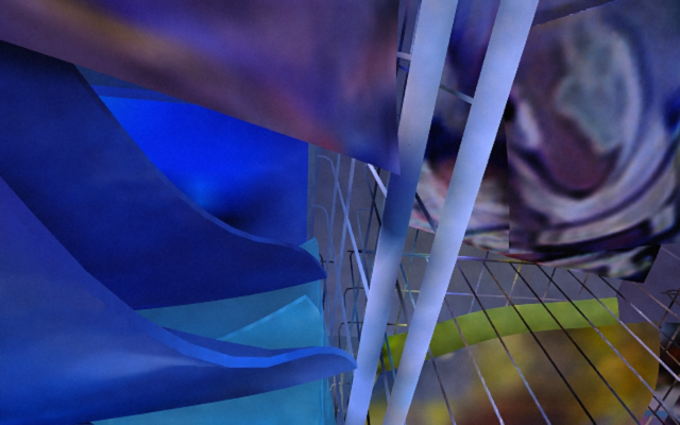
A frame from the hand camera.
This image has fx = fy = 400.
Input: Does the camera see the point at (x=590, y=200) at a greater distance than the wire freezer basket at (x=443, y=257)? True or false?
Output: true
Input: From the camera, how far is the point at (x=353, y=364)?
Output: 7.3 cm
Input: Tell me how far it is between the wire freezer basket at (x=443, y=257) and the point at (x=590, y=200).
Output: 14.5 cm
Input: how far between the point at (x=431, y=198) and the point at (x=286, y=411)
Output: 14.9 cm
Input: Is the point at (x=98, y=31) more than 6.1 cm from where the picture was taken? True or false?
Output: false
